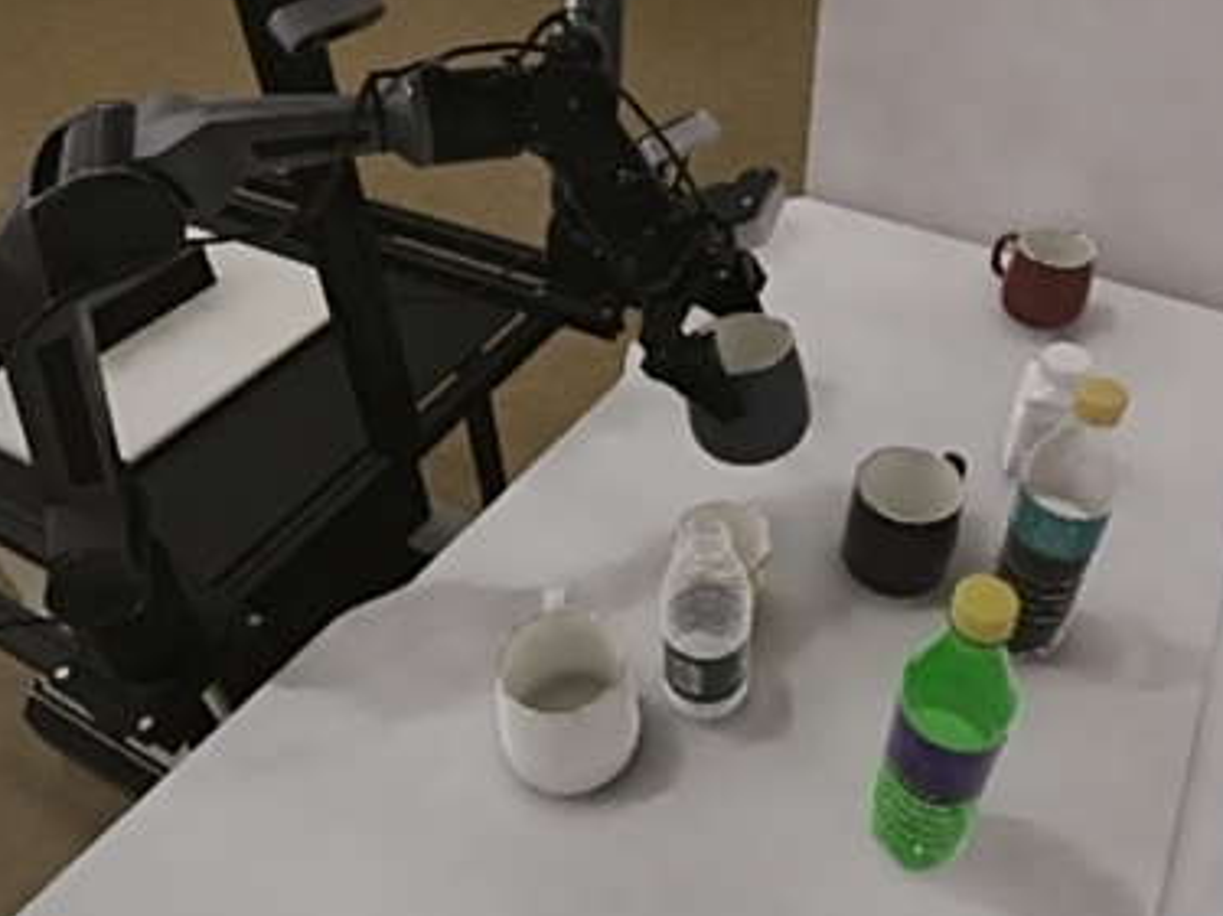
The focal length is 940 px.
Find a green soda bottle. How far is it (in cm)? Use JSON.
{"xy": [918, 816], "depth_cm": 54.4}
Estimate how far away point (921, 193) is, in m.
1.178
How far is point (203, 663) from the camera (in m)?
0.740
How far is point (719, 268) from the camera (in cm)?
62.6
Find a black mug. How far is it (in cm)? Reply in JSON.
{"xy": [885, 536], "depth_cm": 71.5}
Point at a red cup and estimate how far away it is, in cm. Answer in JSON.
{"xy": [1048, 291], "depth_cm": 98.8}
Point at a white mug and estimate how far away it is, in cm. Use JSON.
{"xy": [572, 738], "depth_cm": 59.0}
